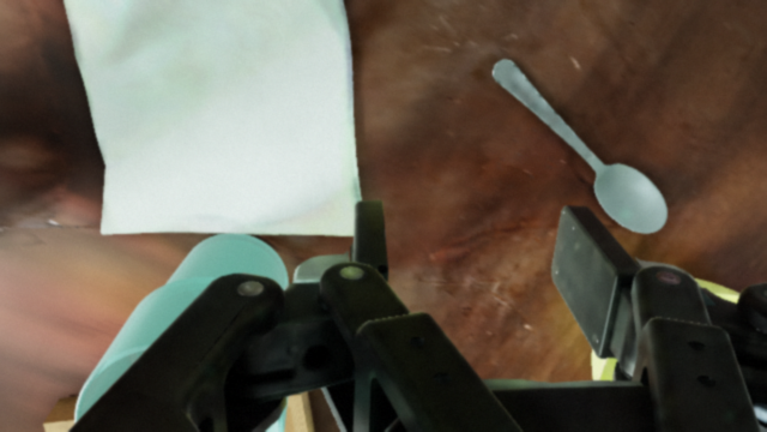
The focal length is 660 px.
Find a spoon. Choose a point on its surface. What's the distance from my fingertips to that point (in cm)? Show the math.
Where the fingertips would meet: pixel (465, 233), depth: about 17.5 cm
Spoon: pixel (635, 205), depth: about 38.9 cm
Ahead = object depth - fingertip depth = 38.9 - 17.5 = 21.4 cm
Right of the fingertips: about 12.6 cm
Down from the fingertips: about -1.1 cm
Distance = sqrt(ahead^2 + right^2 + down^2) = sqrt(21.4^2 + 12.6^2 + (-1.1)^2) = 24.9 cm
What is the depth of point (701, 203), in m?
0.400
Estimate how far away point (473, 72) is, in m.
0.366
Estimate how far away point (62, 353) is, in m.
0.420
